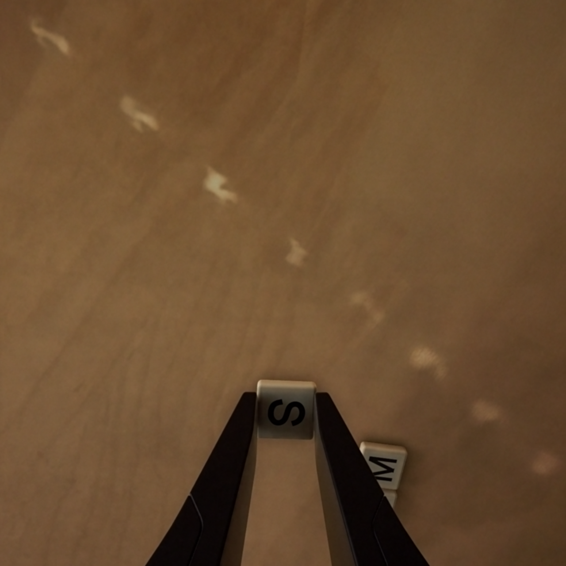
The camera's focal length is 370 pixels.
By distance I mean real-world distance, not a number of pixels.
<question>How far are point 420,59 and point 222,456 from each other? Tell me briefly.</question>
<answer>Estimated: 132 millimeters.</answer>
<question>How far are point 195,502 and point 371,139 from each other? Tell me briefly.</question>
<answer>Estimated: 117 millimeters.</answer>
<question>How far are point 367,459 and point 98,285 from each other? Tell me briefly.</question>
<answer>Estimated: 125 millimeters.</answer>
